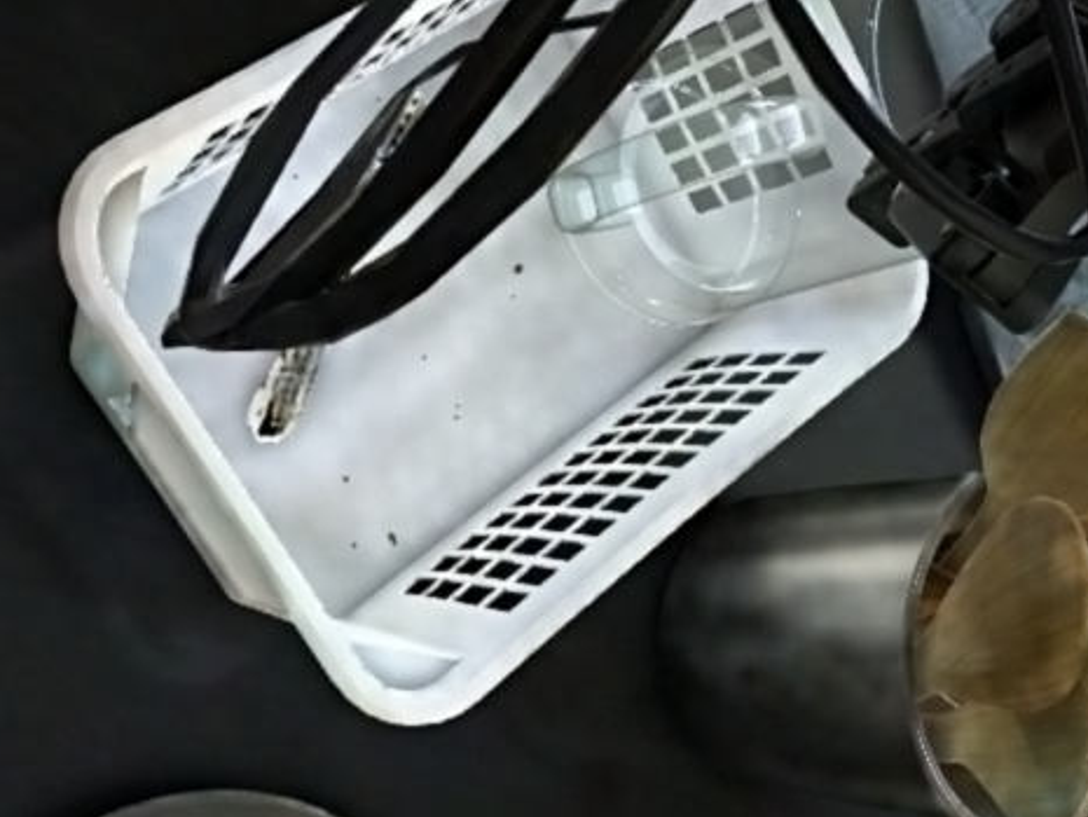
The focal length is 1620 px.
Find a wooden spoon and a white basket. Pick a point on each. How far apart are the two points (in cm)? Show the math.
Wooden spoon: pixel (1016, 572), depth ≈ 45.7 cm
White basket: pixel (494, 368), depth ≈ 63.8 cm
Gap in the image plane ≈ 17.5 cm
Depth gap = 63.8 - 45.7 = 18.1 cm
Straight-line distance = √(gap in the image plane² + depth gap²) = √(17.5² + 18.1²) = 25.2 cm
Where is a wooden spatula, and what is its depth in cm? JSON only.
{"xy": [1068, 392], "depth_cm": 47.9}
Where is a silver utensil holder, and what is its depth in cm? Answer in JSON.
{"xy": [777, 623], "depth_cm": 60.8}
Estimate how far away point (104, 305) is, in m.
0.446
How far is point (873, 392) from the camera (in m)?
0.740
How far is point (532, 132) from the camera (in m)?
0.121
